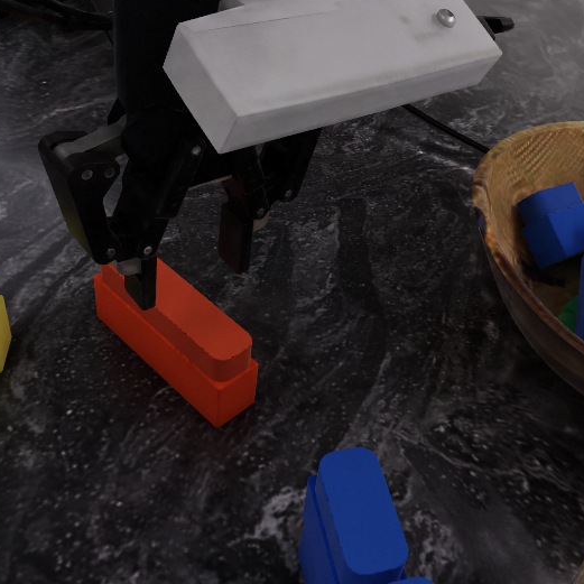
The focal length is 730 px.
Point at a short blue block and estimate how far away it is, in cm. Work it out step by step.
Pixel: (547, 228)
Opposite edges: (544, 189), (573, 256)
Size in pixels = √((573 − 544)² + (256 − 189)²) = 73 px
True size ≈ 6.1 cm
Distance from the camera = focal length × true size ÷ size in pixels = 730 × 6.1 ÷ 73 = 61.0 cm
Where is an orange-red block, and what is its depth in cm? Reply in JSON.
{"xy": [189, 359], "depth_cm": 44.1}
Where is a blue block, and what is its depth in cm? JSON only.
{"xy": [340, 545], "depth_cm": 30.9}
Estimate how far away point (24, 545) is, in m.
0.379
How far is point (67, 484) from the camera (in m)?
0.408
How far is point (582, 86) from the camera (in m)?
0.943
